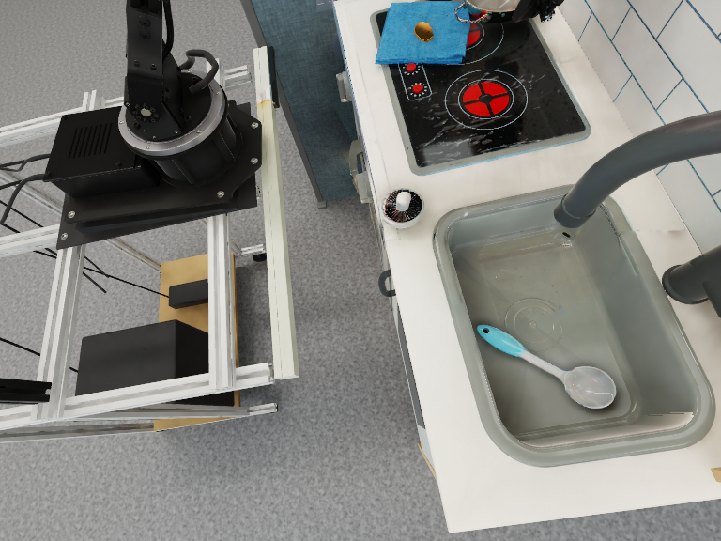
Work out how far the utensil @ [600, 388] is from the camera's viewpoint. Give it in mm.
Approx. 369 mm.
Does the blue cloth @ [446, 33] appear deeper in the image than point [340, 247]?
No.
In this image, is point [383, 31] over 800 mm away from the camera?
No.
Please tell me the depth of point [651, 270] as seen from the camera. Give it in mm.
Approx. 346 mm.
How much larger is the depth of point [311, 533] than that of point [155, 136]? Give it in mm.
Approx. 507 mm.
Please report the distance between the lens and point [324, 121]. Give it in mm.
Approx. 849 mm.
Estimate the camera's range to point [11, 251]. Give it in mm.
Approx. 473 mm.
